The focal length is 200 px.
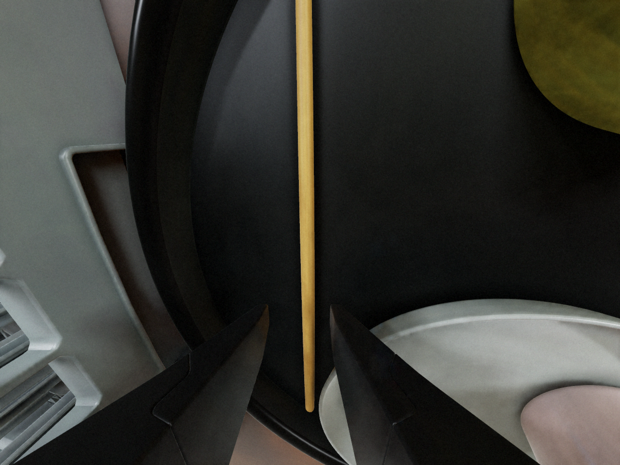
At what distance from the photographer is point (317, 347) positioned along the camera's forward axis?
136mm

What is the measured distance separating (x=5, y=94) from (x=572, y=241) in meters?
0.208

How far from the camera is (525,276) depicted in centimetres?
9.0

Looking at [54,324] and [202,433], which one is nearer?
[202,433]

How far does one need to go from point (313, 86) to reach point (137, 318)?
0.142m

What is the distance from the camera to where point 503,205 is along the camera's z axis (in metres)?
0.081

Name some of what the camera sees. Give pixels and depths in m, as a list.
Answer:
- wooden chopstick [302,97]: 0.075 m

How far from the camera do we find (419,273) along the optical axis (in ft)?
0.328

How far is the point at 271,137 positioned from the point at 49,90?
8.0 cm

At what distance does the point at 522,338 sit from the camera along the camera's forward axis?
0.324ft

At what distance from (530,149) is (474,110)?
2.4cm

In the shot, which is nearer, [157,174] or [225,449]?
[225,449]

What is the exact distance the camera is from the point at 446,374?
4.64 inches

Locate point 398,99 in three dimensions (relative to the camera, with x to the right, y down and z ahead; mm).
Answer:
(33, -49, 75)

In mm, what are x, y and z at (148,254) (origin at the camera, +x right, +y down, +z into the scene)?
(-83, 11, 105)

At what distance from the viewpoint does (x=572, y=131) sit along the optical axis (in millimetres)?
68

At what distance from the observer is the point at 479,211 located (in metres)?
0.084

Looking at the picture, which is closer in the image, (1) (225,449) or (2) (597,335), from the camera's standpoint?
(1) (225,449)
